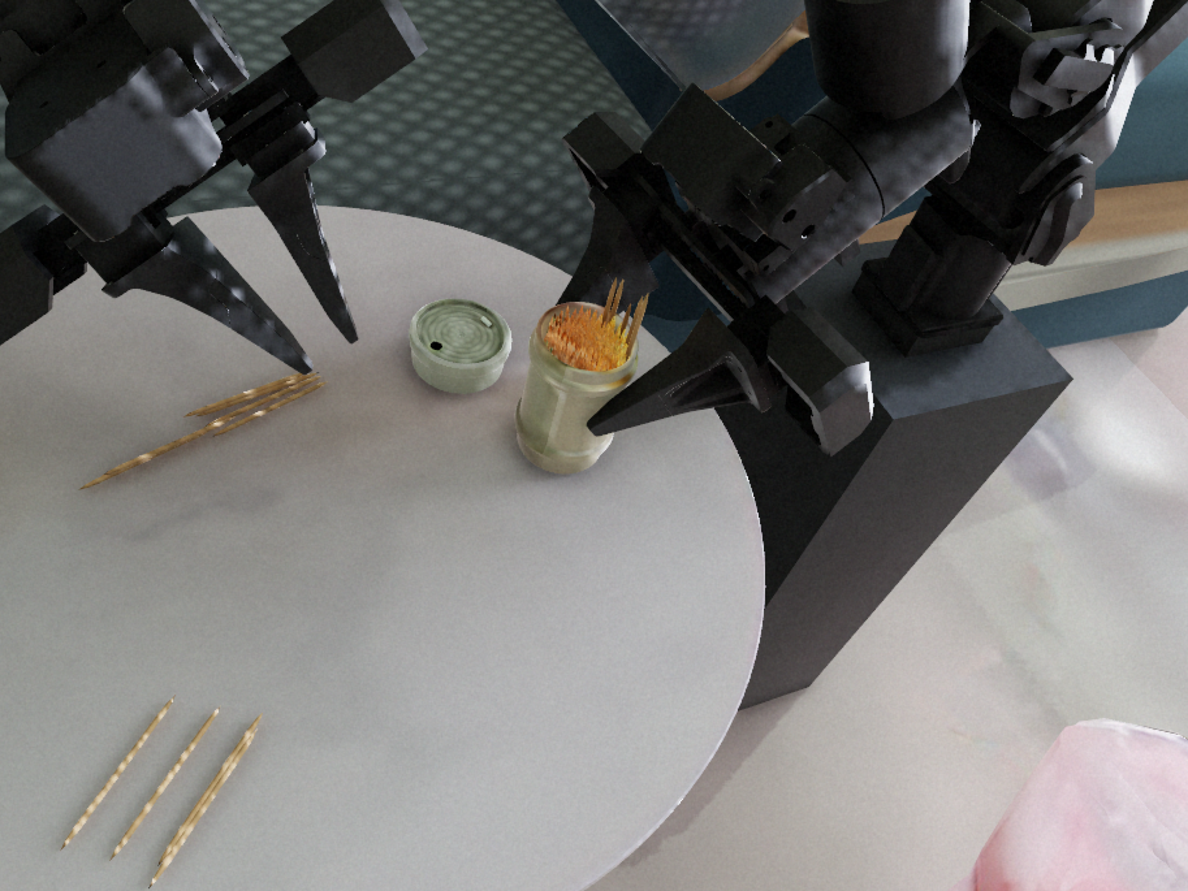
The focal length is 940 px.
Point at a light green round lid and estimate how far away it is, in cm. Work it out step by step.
Location: (459, 327)
Edge pixels: (411, 346), (511, 346)
Apparent size = 511 - 411 = 100 px
True size ≈ 4.9 cm
Distance = focal length * true size / apparent size = 940 * 4.9 / 100 = 46.1 cm
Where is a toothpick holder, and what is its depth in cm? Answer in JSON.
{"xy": [565, 393], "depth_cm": 40.5}
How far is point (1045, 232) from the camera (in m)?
0.476
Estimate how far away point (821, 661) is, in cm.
84.1
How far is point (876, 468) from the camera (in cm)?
56.1
